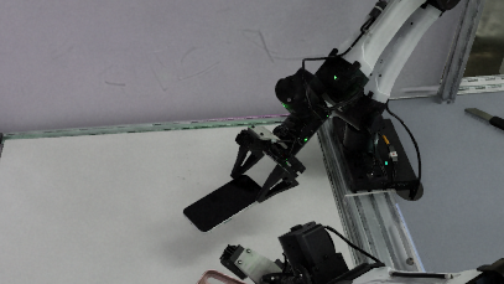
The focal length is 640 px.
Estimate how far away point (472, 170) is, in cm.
130.2
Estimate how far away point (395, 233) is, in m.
1.18
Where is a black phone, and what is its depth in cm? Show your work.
Pixel: (245, 195)
Edge pixels: (191, 224), (257, 183)
Apparent size = √((257 - 191)² + (224 - 183)²) = 78 px
Physical size ≈ 14.7 cm
Depth = focal length · physical size / apparent size = 640 · 14.7 / 78 = 120.6 cm
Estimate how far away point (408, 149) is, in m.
1.36
